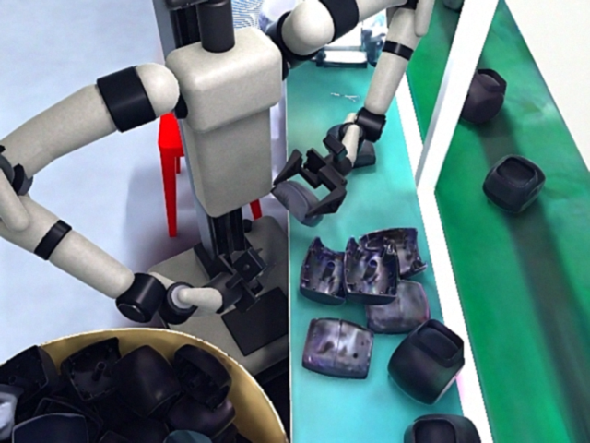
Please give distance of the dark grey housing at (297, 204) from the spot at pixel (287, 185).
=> 4 cm.
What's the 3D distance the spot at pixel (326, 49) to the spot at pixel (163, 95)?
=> 87 cm.
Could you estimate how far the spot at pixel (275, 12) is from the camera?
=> 123 cm.
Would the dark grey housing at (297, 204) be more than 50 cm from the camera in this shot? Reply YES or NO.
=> YES.
